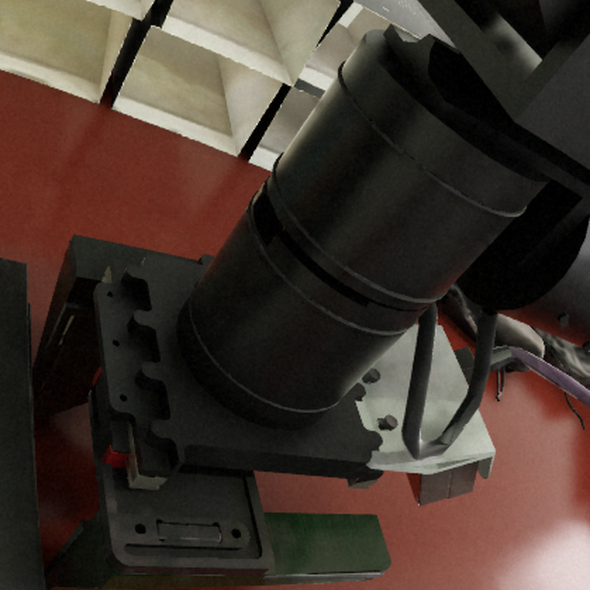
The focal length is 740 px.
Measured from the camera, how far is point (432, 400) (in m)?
0.258

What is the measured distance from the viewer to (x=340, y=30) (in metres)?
0.673

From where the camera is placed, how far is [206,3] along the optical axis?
532 millimetres

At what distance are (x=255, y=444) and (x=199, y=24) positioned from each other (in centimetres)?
37.4

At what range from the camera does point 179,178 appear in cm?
48.3

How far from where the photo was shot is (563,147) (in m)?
0.142

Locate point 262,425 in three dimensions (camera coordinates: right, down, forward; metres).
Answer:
(-0.009, 0.038, 0.213)

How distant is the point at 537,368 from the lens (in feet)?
0.959

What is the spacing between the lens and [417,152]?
15.9cm

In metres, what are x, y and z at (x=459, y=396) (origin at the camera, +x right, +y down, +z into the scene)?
(0.060, 0.035, 0.262)

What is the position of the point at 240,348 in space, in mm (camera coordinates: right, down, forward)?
(-15, 15, 200)

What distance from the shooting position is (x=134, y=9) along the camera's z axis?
1.500ft

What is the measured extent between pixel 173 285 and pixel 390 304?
0.266 ft

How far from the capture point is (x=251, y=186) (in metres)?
0.527
